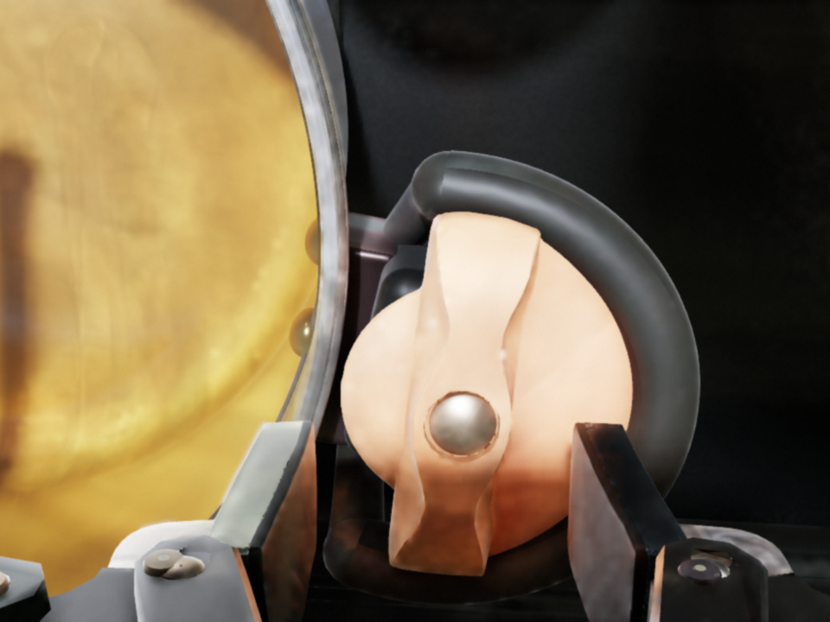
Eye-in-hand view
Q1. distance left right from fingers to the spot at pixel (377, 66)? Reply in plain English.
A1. The lateral shift required before the jaws line up with the spot at pixel (377, 66) is 14mm left.

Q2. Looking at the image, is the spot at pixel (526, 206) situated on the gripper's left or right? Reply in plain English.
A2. To reach the spot at pixel (526, 206), the hand has to go right.

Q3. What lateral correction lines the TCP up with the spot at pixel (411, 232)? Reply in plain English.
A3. To line the gripper up with the spot at pixel (411, 232), it needs to move 5mm left.

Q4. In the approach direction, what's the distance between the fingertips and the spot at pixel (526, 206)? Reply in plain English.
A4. The along-axis distance from the fingertips to the spot at pixel (526, 206) works out to 29mm.

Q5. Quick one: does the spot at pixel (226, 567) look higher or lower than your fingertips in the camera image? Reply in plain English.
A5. In the camera image, the spot at pixel (226, 567) appears lower than the fingertips.

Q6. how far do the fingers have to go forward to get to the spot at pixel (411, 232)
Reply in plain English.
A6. Ignoring sideways offset, the spot at pixel (411, 232) is ahead of the fingertips along the gripper's axis by 53mm.

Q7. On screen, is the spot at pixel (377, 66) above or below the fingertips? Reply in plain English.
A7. In the picture, the spot at pixel (377, 66) is above the fingertips.

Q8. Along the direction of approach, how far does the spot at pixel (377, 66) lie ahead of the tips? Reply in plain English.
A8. Looking down the gripper's axis, the fingertips are behind the spot at pixel (377, 66) by 190mm.

